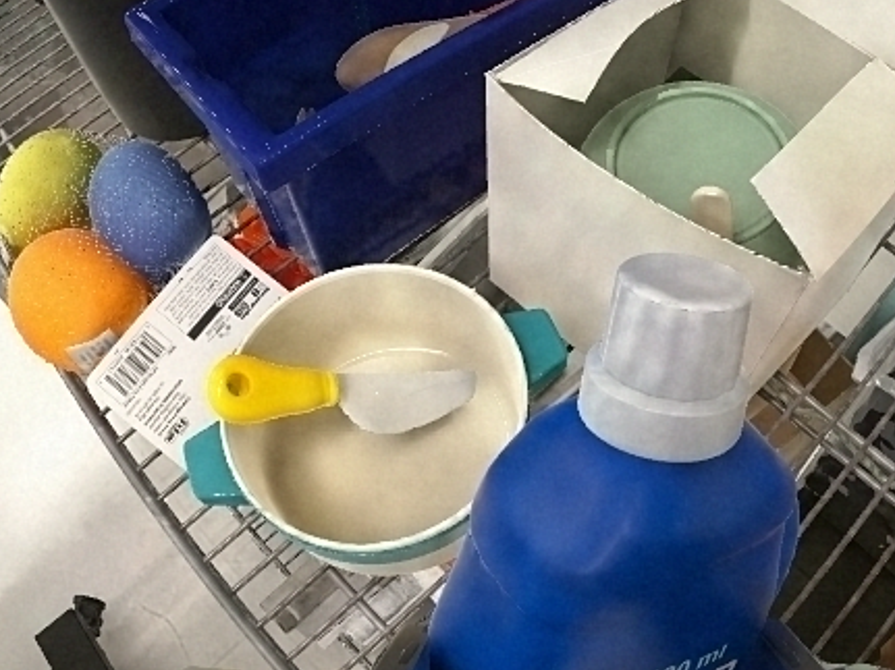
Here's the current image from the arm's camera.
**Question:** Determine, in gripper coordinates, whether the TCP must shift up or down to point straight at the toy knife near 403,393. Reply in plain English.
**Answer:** For pointing at the toy knife near 403,393, the required vertical shift in the gripper frame is up.

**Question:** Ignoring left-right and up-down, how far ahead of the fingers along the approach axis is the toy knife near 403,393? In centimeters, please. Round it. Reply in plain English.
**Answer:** The remaining forward travel before the fingers are even with the toy knife near 403,393 is 20 centimeters.

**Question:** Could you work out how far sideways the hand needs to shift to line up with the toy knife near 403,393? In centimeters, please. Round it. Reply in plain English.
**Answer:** The sideways correction needed to align the end effector with the toy knife near 403,393 is 7 centimeters to the left.

